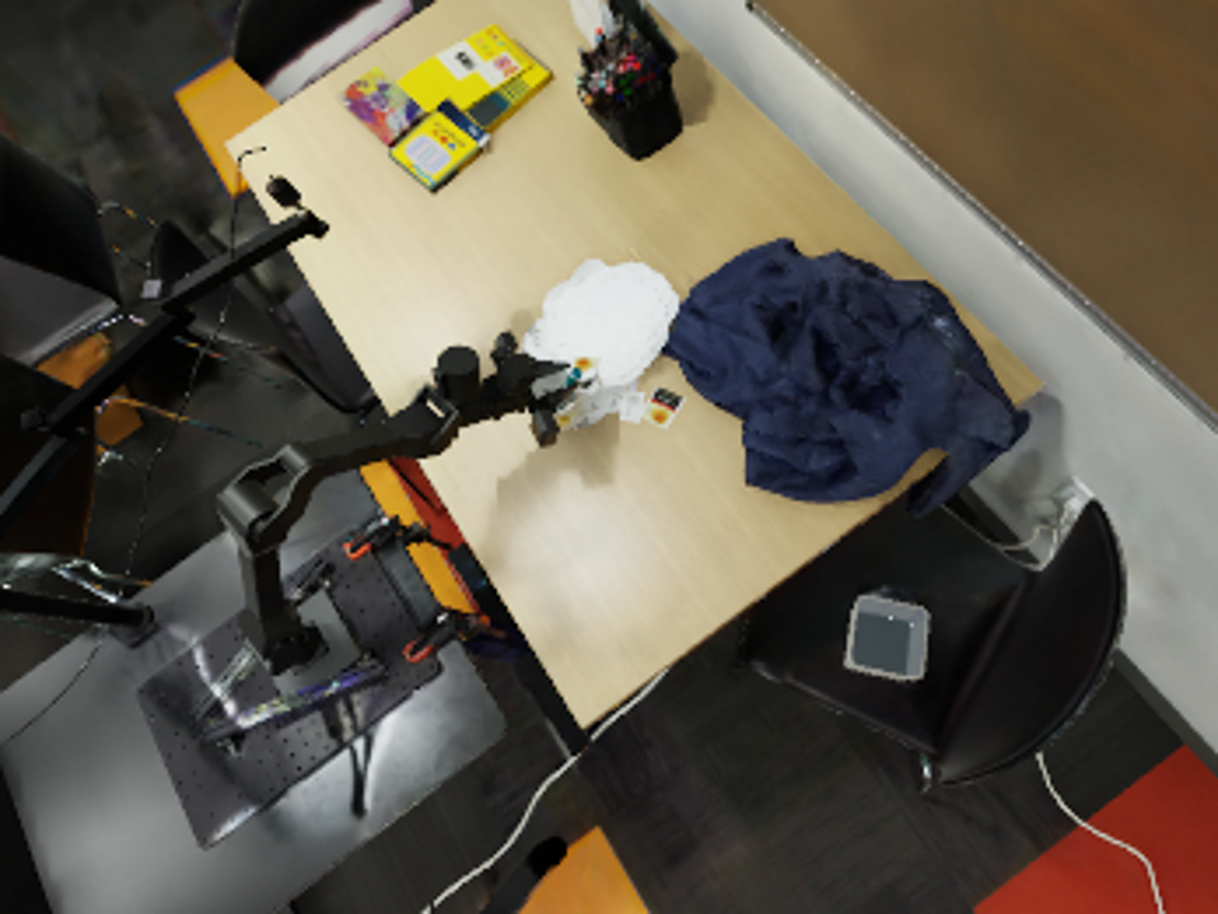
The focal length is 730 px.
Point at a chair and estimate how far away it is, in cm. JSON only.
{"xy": [75, 295], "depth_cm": 199.1}
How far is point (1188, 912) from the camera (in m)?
1.533
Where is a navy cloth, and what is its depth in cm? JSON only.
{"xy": [820, 400], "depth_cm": 116.8}
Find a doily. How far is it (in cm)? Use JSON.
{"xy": [589, 327], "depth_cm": 132.1}
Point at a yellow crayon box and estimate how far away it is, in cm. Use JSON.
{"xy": [495, 110], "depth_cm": 149.2}
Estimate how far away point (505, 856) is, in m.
1.778
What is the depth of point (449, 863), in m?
1.793
